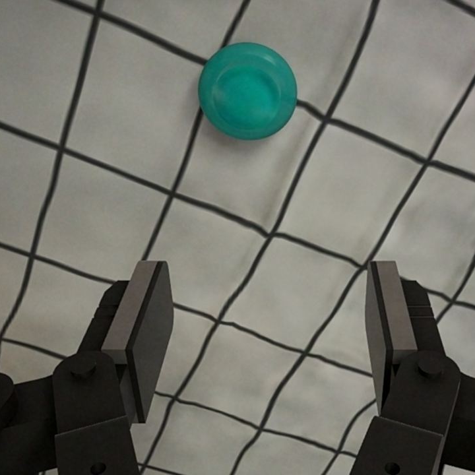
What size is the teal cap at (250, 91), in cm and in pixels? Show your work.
Actual size ~ 3.0 cm
Opposite edges: (198, 91), (297, 91)
Size in pixels = 297 - 198 = 99 px
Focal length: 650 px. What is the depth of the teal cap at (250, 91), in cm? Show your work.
Distance from the camera = focal length * actual size / size in pixels = 650 * 3.0 / 99 = 19.7 cm
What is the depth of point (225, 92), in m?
0.196
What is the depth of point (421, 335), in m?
0.146
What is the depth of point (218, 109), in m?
0.200
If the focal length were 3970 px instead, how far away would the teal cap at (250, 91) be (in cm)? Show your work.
Distance from the camera = focal length * actual size / size in pixels = 3970 * 3.0 / 99 = 120.3 cm
